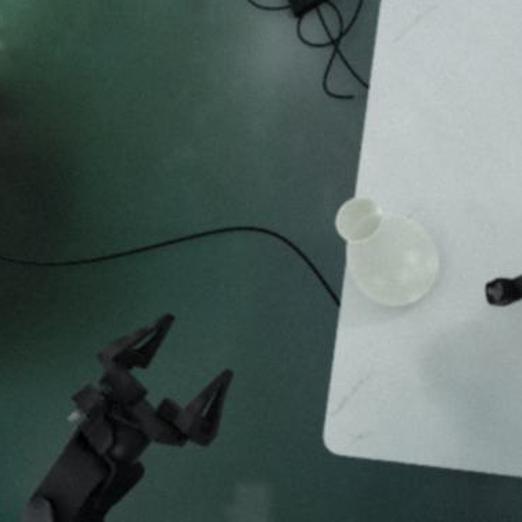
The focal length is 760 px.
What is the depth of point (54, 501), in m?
0.802
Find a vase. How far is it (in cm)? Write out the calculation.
Location: (409, 256)
Edges: (362, 291), (401, 216)
Size in pixels = √((401 − 362)² + (291 − 216)²) = 85 px
Physical size ≈ 10.9 cm
Depth = focal length × physical size ÷ size in pixels = 760 × 10.9 ÷ 85 = 97.5 cm
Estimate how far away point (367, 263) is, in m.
0.881
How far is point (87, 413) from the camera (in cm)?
73.2
